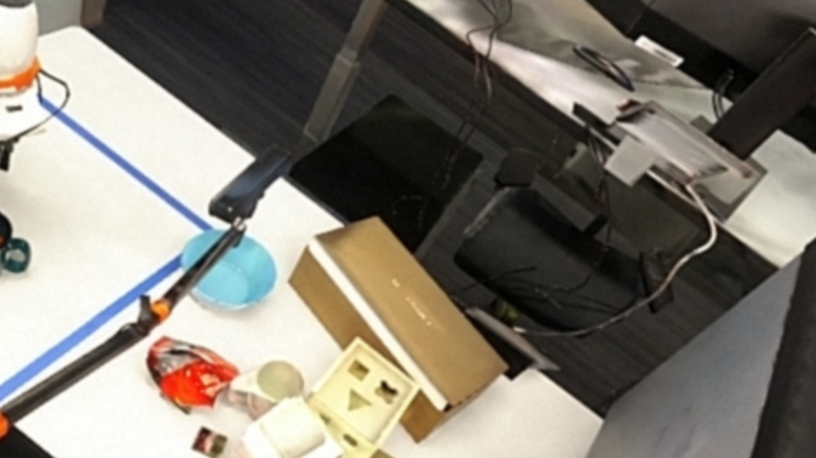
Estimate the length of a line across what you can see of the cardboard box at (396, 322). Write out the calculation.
Physical span: about 42.2 cm
Edges: (324, 232), (464, 407)
Span in pixels = sqrt((464 - 324)^2 + (407 - 232)^2) = 224 px
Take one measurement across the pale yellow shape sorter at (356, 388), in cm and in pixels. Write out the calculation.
Physical span: about 12.0 cm
Edges: (335, 372), (392, 417)
Span in pixels = sqrt((392 - 335)^2 + (417 - 372)^2) = 73 px
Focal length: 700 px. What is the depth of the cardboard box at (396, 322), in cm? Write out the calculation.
Depth = focal length * physical span / span in pixels = 700 * 42.2 / 224 = 131.9 cm
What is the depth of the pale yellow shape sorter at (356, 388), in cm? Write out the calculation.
Depth = focal length * physical span / span in pixels = 700 * 12.0 / 73 = 115.1 cm
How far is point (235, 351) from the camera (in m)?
1.266
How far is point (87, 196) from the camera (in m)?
1.343
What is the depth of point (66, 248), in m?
1.251
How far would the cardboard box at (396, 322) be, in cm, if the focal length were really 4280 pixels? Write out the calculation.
Depth = focal length * physical span / span in pixels = 4280 * 42.2 / 224 = 806.3 cm
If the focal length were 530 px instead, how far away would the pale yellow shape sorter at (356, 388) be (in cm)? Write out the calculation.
Depth = focal length * physical span / span in pixels = 530 * 12.0 / 73 = 87.1 cm
